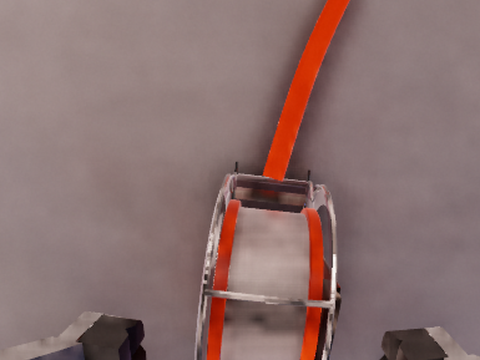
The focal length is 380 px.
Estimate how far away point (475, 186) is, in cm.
12.1
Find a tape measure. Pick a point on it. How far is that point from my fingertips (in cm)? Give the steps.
Where the fingertips would meet: at (262, 351), depth ≈ 8.7 cm
Tape measure: at (297, 312), depth ≈ 7.1 cm
Forward = object depth − fingertip depth = 7.1 − 8.7 = -1.6 cm
Right of the fingertips ≈ 0.7 cm
Down from the fingertips ≈ -1.7 cm
Distance = √(forward² + right² + down²) = √((-1.6)² + 0.7² + (-1.7)²) = 2.4 cm
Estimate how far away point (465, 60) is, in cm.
11.7
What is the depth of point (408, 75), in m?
0.12
